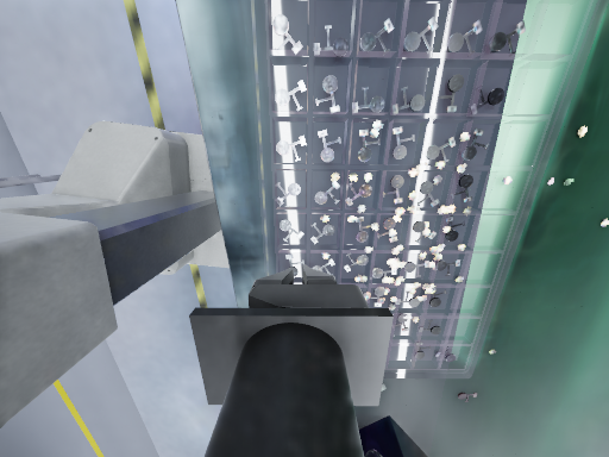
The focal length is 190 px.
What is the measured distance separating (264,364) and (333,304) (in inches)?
1.78

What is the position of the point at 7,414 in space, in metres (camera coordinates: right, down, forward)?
(-0.268, 0.168, 0.170)

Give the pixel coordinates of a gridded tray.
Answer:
(513, 124)

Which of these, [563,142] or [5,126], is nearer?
[563,142]

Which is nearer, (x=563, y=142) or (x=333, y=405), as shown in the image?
(x=333, y=405)

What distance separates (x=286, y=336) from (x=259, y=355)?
1.3 cm

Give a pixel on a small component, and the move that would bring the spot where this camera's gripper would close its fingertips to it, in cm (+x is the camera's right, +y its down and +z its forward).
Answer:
(414, 37), offset (9.4, -19.8, -5.1)

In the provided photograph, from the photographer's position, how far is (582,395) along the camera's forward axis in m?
0.281

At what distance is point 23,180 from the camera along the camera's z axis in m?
0.655

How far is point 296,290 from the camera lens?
0.116 metres

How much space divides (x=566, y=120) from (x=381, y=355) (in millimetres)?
274

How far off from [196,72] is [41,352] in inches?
12.27

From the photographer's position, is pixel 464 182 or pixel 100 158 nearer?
pixel 464 182

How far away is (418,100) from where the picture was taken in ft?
0.533

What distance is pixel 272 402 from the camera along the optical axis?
6.2cm

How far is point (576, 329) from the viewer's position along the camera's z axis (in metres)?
0.245

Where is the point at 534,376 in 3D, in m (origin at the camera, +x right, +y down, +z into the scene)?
(0.330, 0.212, 0.269)

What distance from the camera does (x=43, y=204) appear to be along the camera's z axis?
0.385 meters

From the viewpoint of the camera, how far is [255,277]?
0.717 ft
